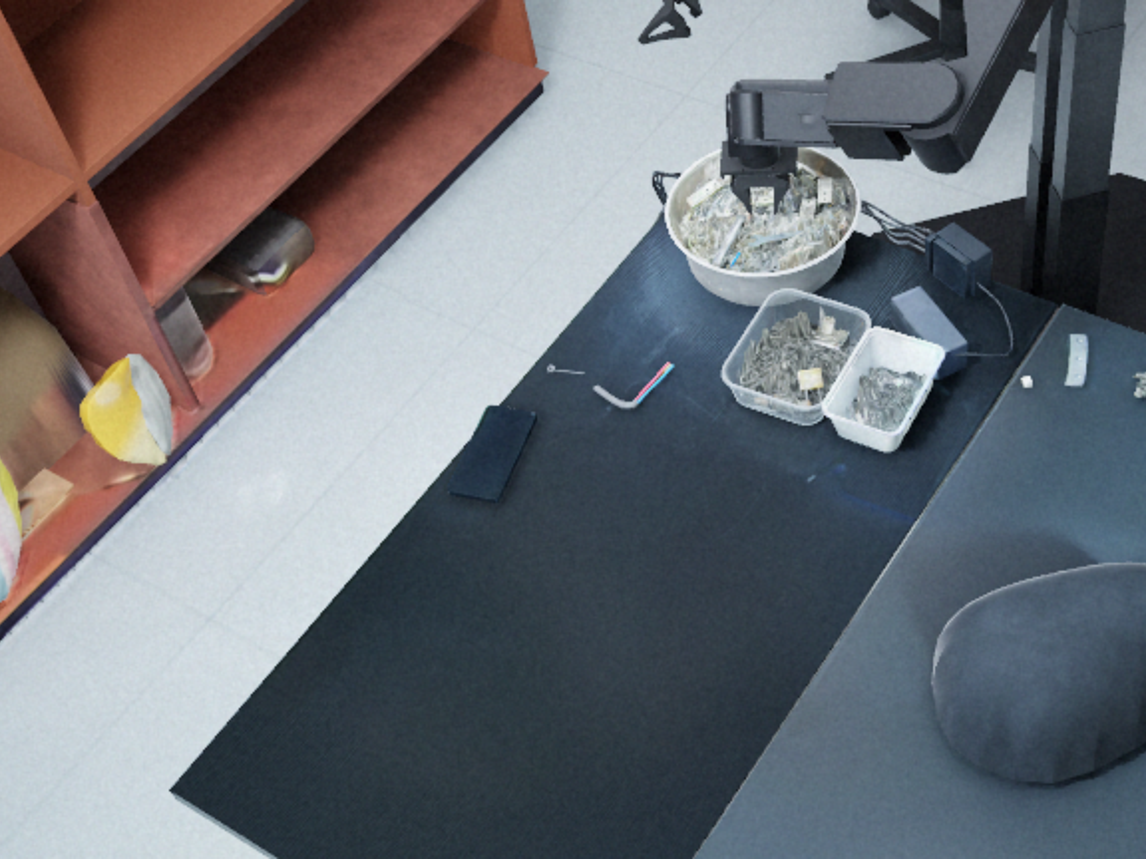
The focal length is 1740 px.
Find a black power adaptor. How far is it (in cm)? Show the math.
Pixel: (954, 269)
Opposite edges: (928, 236), (990, 283)
Size in pixels = sqrt((990 - 928)**2 + (283 - 236)**2) = 78 px
True size ~ 11.2 cm
Depth = focal length * true size / size in pixels = 1740 * 11.2 / 78 = 249.8 cm
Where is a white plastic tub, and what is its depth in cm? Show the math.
Pixel: (886, 352)
Opposite edges: (851, 439), (910, 336)
Size in pixels = sqrt((910 - 851)**2 + (439 - 336)**2) = 119 px
True size ~ 16.7 cm
Depth = focal length * true size / size in pixels = 1740 * 16.7 / 119 = 244.2 cm
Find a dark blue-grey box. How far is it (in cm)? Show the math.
Pixel: (906, 313)
Opposite edges: (897, 294), (959, 369)
Size in pixels = sqrt((959 - 897)**2 + (369 - 294)**2) = 97 px
True size ~ 13.8 cm
Depth = focal length * true size / size in pixels = 1740 * 13.8 / 97 = 247.5 cm
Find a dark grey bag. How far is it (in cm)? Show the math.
Pixel: (1127, 669)
Opposite edges: (1074, 569), (1134, 749)
Size in pixels = sqrt((1134 - 1074)**2 + (749 - 569)**2) = 190 px
True size ~ 21.4 cm
Depth = focal length * true size / size in pixels = 1740 * 21.4 / 190 = 196.0 cm
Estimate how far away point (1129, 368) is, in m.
2.350
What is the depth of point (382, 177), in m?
3.723
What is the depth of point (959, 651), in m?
1.969
